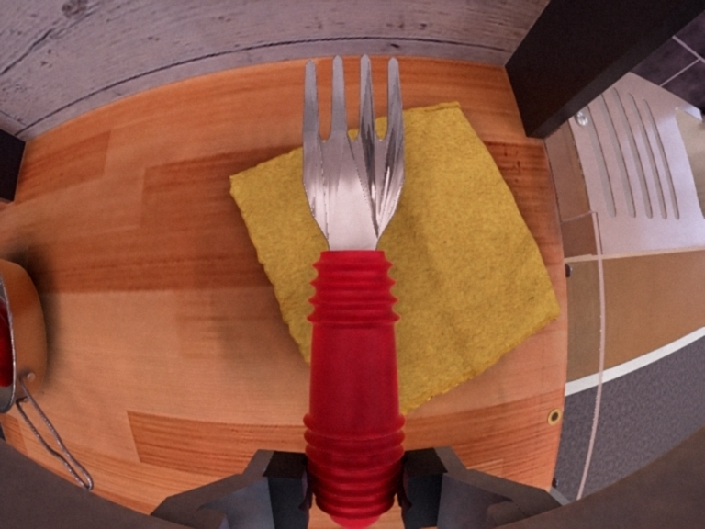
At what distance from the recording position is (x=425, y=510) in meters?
0.058

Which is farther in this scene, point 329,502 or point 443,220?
point 443,220

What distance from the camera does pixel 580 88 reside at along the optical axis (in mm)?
88

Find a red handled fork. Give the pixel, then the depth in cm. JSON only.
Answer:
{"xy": [356, 454], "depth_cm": 6.2}

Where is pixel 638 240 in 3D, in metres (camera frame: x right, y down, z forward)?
(0.143, -0.012, 0.110)

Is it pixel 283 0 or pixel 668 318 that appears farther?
pixel 668 318

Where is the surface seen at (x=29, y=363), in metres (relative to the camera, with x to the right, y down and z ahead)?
(-0.183, 0.056, 0.102)

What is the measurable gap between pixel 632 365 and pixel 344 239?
31.7 centimetres

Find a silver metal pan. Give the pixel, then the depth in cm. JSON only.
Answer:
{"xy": [35, 352], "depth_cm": 10.8}

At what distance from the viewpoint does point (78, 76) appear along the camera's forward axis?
0.100 metres

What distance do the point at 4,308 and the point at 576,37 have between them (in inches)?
12.88

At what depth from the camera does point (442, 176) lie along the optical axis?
119mm

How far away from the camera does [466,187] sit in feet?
0.398

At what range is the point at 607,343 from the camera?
204 millimetres

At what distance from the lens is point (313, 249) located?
0.120 meters

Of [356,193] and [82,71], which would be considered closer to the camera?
[356,193]

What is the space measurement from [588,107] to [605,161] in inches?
1.20

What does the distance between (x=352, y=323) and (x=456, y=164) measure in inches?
3.54

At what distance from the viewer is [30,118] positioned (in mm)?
111
